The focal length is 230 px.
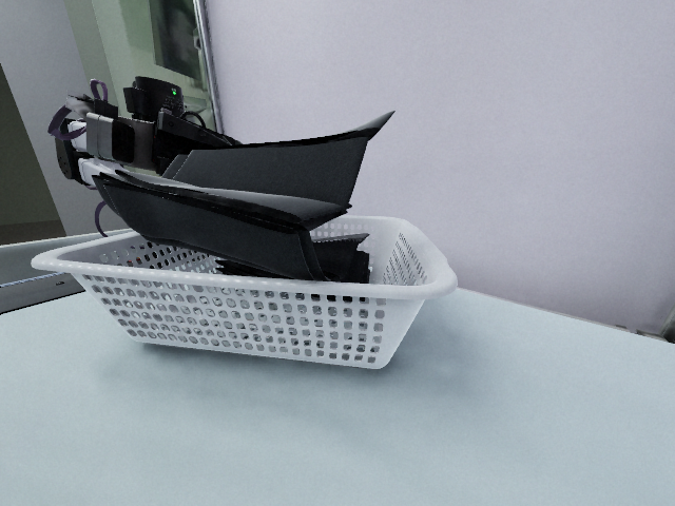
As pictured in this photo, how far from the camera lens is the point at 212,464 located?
0.475 ft

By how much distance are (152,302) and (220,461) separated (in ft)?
0.44

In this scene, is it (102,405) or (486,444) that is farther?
(102,405)

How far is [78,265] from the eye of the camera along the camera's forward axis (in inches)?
6.71

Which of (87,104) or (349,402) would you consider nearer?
(349,402)

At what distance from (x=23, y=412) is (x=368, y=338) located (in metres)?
0.27

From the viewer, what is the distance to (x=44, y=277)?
39.7cm

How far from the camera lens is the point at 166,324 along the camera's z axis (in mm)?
212

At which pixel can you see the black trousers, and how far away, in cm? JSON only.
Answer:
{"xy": [191, 209], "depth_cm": 15.2}

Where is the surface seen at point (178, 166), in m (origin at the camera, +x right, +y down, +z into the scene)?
(-0.187, -0.102, 0.266)

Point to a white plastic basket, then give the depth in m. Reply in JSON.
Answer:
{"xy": [396, 310], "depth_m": 0.164}

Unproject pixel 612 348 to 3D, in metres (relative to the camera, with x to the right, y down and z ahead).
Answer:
(0.302, 0.105, 0.248)

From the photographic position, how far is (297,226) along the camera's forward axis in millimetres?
130

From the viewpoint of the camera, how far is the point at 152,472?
0.461ft

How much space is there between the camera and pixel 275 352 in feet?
0.70

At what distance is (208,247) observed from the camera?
0.19 metres

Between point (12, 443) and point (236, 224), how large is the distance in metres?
0.22

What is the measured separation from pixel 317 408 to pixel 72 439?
0.562ft

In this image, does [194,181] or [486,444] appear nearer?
[486,444]
